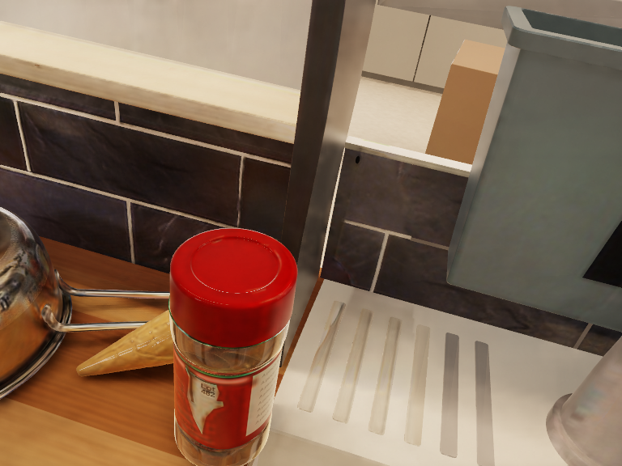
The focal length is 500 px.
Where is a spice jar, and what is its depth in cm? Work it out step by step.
Position in the image: (233, 407)
Opposite edges: (174, 379), (274, 397)
Apparent size = √((274 - 174)² + (397 - 379)²) = 102 px
Actual size ≈ 4.1 cm
Distance from the camera = focal length · actual size / apparent size = 500 · 4.1 / 102 = 20.1 cm
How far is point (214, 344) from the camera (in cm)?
16.6
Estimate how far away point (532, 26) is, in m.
0.22
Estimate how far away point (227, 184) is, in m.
0.27
